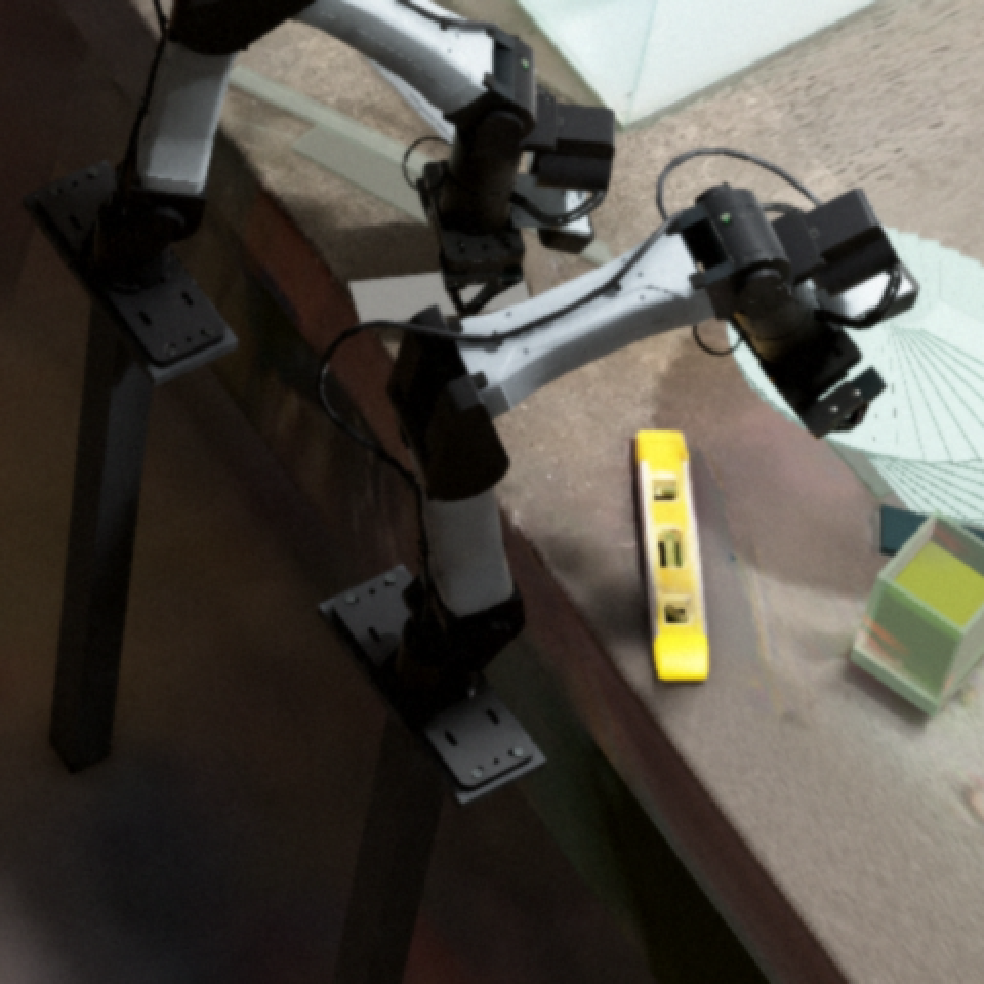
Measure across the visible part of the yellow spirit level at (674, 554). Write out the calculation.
True span ≈ 4.5 cm
Opposite edges: (643, 557), (698, 552)
Span in the image = sqrt((698 - 643)^2 + (557 - 552)^2) = 55 px
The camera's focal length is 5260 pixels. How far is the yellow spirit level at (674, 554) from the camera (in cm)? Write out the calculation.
Distance = focal length * true span / span in the image = 5260 * 4.5 / 55 = 430.4 cm
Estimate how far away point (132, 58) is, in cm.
454.5
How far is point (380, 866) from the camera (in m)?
4.368
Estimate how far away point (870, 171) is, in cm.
451.5
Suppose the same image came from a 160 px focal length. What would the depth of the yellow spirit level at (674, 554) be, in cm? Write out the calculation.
Distance = focal length * true span / span in the image = 160 * 4.5 / 55 = 13.1 cm
